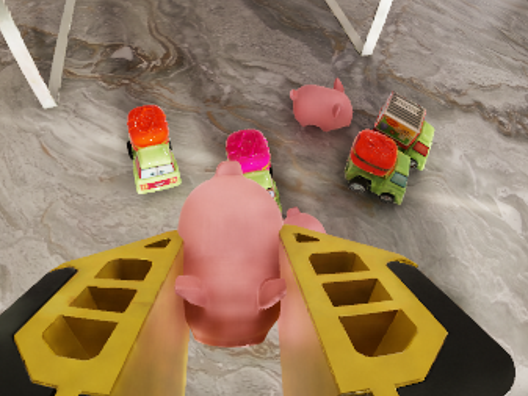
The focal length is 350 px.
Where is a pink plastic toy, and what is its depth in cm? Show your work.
Location: (243, 246)
Edge pixels: (183, 254), (278, 254)
Span in pixels = 278 - 183 = 95 px
Physical span ~ 2.3 cm
Depth = focal length * physical span / span in pixels = 350 * 2.3 / 95 = 8.5 cm
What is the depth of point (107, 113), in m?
0.263
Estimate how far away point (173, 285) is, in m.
0.069
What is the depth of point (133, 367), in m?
0.042
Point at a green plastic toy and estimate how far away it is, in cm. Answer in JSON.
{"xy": [372, 152], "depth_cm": 20.4}
